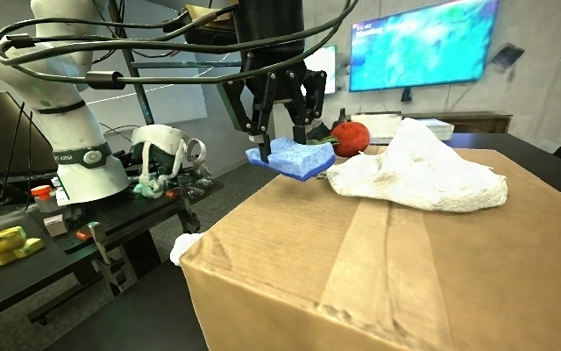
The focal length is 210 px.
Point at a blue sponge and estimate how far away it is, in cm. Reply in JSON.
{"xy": [291, 159], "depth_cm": 22.4}
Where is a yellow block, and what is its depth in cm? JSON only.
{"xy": [10, 239], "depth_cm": 44.6}
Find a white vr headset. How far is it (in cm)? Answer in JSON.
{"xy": [171, 155], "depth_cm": 66.8}
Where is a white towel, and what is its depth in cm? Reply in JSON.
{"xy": [415, 179], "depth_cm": 22.2}
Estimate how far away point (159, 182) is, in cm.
67.9
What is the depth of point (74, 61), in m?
0.527
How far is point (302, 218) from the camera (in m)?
0.234
